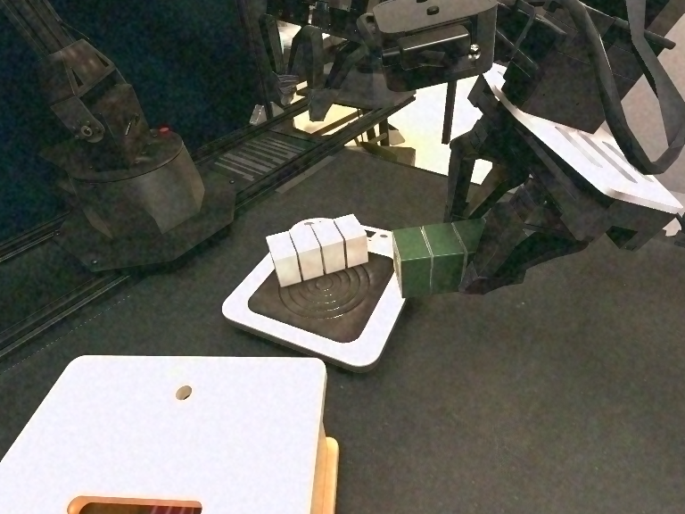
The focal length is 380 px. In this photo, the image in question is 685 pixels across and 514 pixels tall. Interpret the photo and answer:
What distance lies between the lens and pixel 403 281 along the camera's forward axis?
0.866 feet

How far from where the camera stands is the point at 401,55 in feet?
0.473

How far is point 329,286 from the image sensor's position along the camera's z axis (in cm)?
35.7

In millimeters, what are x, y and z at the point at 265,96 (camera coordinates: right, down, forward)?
(-144, -299, 708)

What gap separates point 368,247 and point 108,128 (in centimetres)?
27.9

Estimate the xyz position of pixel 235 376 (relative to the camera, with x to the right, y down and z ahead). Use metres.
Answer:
(-0.058, 0.064, 0.205)

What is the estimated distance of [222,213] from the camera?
0.454 m

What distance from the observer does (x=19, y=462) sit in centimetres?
17.8

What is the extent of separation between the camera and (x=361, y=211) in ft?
1.659

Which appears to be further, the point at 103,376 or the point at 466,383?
the point at 466,383

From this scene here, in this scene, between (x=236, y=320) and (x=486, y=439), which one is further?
(x=236, y=320)

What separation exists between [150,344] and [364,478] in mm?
235

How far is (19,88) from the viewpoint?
0.488 meters

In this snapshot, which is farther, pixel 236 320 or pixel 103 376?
pixel 236 320

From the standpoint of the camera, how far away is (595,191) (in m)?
0.159

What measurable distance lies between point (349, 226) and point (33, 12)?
0.328 metres

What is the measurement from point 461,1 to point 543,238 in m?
0.133
